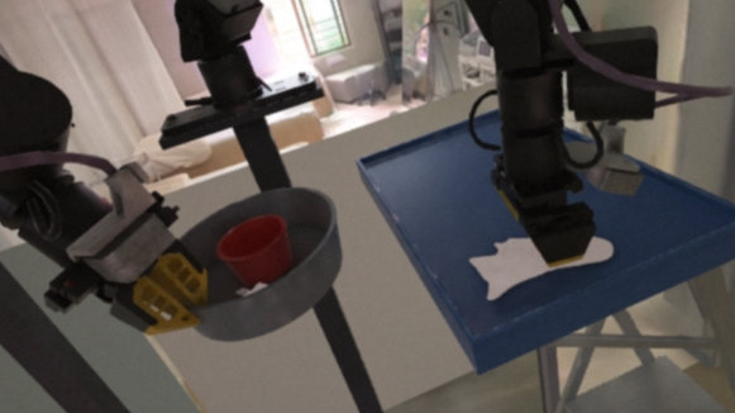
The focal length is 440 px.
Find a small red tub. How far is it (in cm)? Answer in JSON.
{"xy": [253, 241], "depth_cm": 46.6}
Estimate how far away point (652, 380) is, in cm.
119.6
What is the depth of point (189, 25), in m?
0.486
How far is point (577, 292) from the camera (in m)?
0.429
